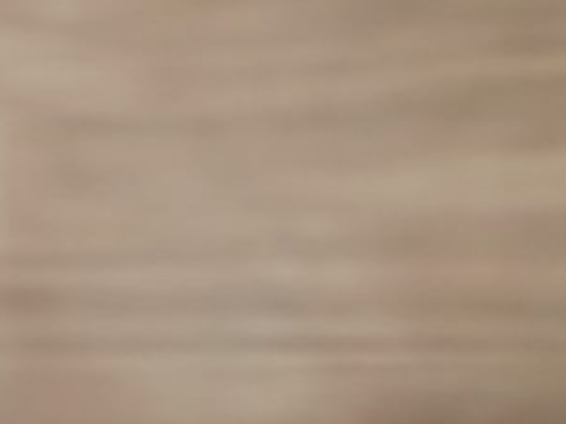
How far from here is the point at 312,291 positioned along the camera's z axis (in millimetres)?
298

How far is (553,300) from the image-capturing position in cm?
30.0

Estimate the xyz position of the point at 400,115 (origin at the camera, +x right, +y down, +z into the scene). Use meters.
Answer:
(0.025, -0.020, 0.284)

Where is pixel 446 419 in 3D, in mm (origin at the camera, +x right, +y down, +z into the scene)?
(37, 48, 310)

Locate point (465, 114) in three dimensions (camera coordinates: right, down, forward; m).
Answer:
(0.039, -0.021, 0.285)

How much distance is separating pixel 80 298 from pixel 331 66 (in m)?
0.076

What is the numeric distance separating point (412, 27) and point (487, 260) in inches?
2.19

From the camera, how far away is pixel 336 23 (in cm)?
27.7

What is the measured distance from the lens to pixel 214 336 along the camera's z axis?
30.2 centimetres

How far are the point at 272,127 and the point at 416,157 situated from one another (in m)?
0.032

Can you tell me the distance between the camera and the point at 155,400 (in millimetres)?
307

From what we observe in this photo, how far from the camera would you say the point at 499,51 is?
0.919ft

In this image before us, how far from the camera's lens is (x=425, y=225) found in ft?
0.962

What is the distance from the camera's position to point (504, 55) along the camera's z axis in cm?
28.0

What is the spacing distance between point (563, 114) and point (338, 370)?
0.076m

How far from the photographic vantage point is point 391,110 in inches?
11.18
